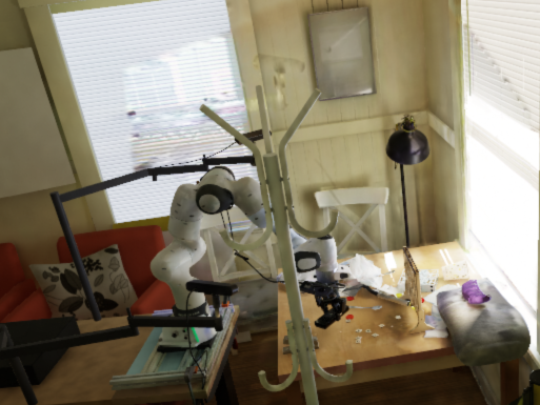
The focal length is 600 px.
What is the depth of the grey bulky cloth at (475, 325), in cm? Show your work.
Real size ≈ 27.8 cm
Edge pixels: (450, 334), (519, 311)
Apparent size = √((519 − 450)² + (334 − 311)²) = 73 px
Distance = focal length × real size ÷ apparent size = 600 × 27.8 ÷ 73 = 228.5 cm
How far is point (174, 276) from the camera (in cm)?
211.0
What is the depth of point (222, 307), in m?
2.545
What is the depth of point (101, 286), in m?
3.213
